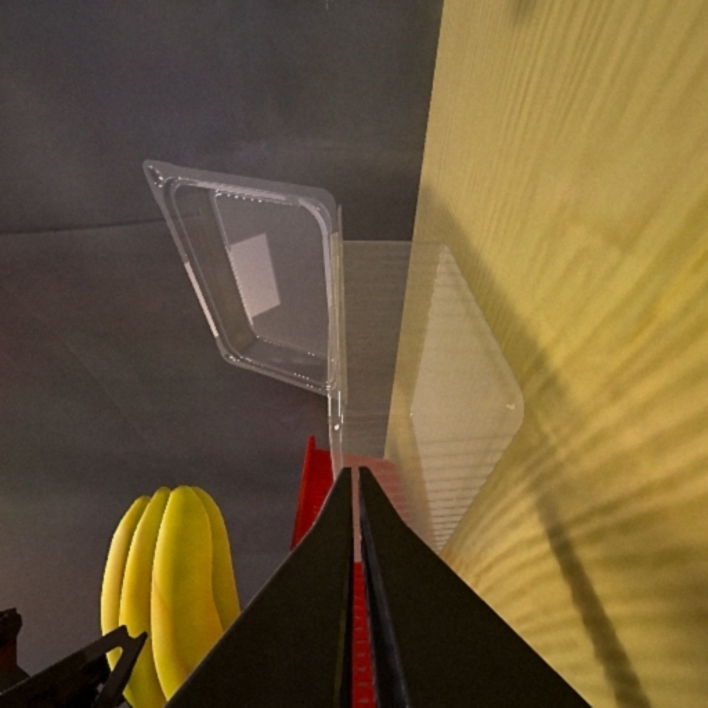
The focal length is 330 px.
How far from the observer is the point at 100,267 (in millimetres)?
317

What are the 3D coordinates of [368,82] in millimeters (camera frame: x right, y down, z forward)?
(10, -191, 232)

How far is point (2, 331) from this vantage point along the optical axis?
1.260 feet

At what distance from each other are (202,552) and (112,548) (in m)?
0.086

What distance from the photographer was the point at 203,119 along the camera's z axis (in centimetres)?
25.5

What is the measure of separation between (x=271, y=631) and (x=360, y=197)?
29.3cm

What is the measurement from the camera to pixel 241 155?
10.67 inches

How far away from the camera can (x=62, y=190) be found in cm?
27.3

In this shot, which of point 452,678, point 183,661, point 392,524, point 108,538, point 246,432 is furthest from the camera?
point 108,538

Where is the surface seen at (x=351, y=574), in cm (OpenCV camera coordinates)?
(-0.1, 5.7, 8.5)

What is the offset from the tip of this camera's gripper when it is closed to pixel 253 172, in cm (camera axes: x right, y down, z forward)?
(-8.5, -19.4, 17.3)

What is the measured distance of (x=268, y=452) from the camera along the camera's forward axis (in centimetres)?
57.5

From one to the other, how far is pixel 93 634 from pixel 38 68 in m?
0.693

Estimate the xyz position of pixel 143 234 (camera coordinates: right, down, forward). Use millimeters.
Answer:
(-190, -108, 298)

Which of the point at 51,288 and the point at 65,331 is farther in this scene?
the point at 65,331

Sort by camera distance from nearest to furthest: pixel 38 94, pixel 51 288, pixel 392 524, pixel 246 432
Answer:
pixel 392 524, pixel 38 94, pixel 51 288, pixel 246 432

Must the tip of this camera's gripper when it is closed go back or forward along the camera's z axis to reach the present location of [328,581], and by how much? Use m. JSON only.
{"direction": "back", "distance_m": 0.053}

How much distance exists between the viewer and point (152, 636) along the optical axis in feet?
0.677

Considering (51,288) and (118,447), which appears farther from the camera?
(118,447)

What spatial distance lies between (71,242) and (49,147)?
0.077m

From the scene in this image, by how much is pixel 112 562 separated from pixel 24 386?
35.2 cm

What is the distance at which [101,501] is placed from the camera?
2.040 feet

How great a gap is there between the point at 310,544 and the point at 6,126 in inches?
14.60

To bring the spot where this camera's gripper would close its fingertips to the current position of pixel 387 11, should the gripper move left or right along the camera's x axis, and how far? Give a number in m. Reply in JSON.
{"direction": "right", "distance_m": 0.021}

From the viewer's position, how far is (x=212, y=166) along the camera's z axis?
0.898 ft

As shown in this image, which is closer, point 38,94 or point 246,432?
point 38,94

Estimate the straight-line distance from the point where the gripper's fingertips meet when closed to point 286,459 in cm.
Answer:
52.4
